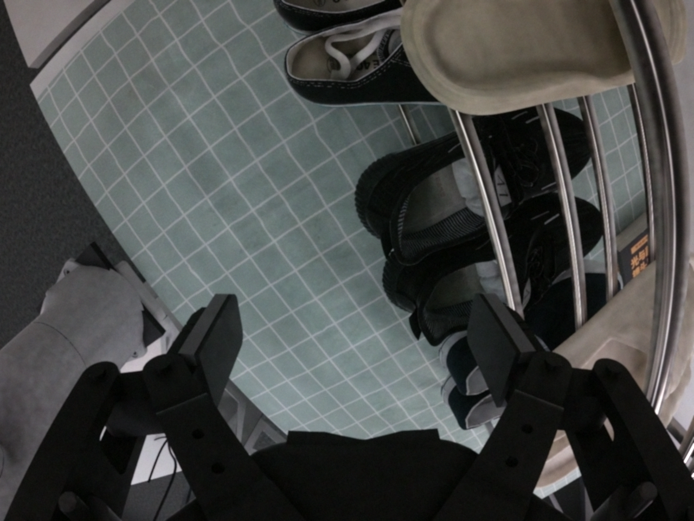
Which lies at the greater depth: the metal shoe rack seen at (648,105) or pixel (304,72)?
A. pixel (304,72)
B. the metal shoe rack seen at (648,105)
A
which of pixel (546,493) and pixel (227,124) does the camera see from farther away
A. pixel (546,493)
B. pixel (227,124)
A
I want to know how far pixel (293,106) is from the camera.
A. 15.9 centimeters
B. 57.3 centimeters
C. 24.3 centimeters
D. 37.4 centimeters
D
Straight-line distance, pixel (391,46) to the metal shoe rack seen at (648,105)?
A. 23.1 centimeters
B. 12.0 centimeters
A
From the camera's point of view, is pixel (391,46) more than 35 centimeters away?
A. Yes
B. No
B
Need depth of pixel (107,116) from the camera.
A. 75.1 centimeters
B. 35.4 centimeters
B
